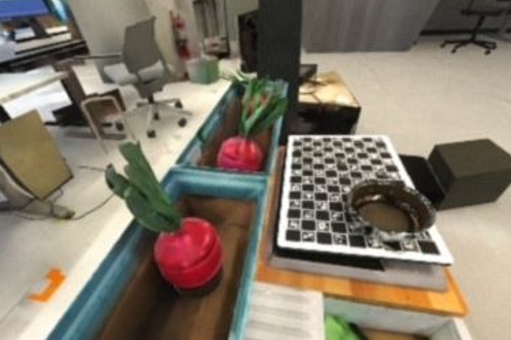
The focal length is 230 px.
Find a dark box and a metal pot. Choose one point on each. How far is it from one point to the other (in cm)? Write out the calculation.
Dark box: pixel (458, 171), depth: about 99.0 cm
Metal pot: pixel (401, 223), depth: about 30.9 cm
Difference across the image: about 70.9 cm
Depth difference = 99.0 - 30.9 = 68.1 cm
Total distance = sqrt(difference across the image^2 + depth difference^2) = sqrt(70.9^2 + 68.1^2) = 98.3 cm
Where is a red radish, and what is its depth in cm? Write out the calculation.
Pixel: (176, 258)
Edges: (121, 142), (206, 281)
Apparent size = sqrt((206 - 121)^2 + (281 - 142)^2) = 163 px
Real size: about 11.1 cm
Depth = focal length * real size / apparent size = 230 * 11.1 / 163 = 15.7 cm
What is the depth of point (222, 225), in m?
0.247
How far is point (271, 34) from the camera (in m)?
0.419
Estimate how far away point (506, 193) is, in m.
1.166
